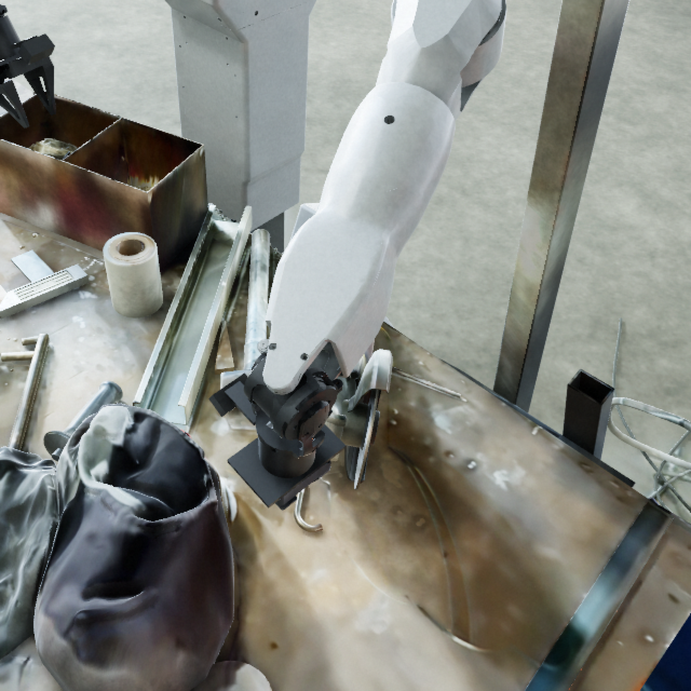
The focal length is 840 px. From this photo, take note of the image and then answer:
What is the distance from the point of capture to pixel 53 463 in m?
1.029

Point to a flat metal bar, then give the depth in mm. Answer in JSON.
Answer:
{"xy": [14, 305], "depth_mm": 1245}

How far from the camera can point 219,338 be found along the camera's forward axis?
1250 mm

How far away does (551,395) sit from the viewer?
2.446 m

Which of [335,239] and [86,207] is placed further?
[86,207]

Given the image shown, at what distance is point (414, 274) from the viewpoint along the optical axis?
109.77 inches

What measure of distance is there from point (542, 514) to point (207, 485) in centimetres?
42.8

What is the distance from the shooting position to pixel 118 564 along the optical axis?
86.4cm

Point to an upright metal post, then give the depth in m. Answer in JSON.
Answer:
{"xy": [560, 129], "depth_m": 0.838}

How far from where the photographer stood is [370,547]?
101.7 centimetres

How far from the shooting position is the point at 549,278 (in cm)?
101.2

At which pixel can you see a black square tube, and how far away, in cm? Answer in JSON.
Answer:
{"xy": [582, 408], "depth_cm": 107.2}

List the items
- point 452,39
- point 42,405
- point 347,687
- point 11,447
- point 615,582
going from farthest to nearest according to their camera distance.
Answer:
point 42,405, point 11,447, point 615,582, point 347,687, point 452,39

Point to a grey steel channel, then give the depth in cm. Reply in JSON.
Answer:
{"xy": [163, 374], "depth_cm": 118.9}

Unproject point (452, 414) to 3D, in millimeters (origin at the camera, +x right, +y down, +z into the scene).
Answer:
(151, 96, 1175)

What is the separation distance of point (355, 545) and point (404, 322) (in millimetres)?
1646

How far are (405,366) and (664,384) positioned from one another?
1542 mm

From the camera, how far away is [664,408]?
8.001 ft

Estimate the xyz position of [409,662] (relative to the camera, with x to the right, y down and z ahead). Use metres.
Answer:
(0.071, 0.349, 0.920)

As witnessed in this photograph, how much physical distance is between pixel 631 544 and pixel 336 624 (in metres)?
0.383

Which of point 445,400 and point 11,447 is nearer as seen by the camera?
point 11,447
